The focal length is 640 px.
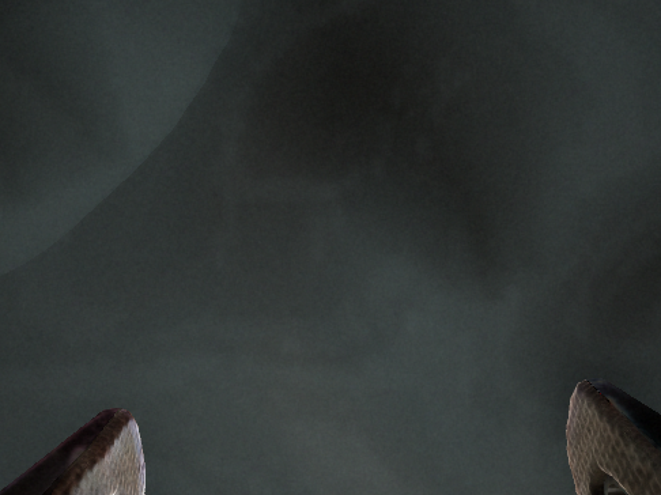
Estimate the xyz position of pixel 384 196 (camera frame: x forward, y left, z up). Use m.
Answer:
(0.106, -0.009, 0.008)

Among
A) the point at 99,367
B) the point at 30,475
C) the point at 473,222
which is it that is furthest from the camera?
the point at 99,367

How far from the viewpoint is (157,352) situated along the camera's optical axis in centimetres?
13.2

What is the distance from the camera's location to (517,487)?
127 millimetres

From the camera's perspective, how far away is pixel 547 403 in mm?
116

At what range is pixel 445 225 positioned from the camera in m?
0.107

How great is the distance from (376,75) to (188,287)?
54 mm

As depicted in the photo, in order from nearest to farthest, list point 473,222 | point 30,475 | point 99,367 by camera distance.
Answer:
point 30,475
point 473,222
point 99,367

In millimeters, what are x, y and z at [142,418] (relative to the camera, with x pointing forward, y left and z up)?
(140, 41, -37)

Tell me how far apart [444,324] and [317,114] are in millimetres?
43

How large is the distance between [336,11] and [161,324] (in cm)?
6.9

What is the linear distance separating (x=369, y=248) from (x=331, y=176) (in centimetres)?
1.4

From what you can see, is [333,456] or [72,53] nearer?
[72,53]

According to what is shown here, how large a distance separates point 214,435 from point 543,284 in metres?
0.078

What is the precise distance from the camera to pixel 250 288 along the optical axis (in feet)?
0.398

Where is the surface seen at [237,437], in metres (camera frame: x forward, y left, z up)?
(0.141, 0.021, -0.042)

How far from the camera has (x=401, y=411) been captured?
122 millimetres

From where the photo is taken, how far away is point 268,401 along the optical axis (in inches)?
5.26

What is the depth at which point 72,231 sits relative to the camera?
12.6cm

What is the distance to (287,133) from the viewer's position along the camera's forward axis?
111 millimetres

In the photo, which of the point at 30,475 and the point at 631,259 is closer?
the point at 30,475

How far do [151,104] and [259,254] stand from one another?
3.4 cm

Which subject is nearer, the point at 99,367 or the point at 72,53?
the point at 72,53
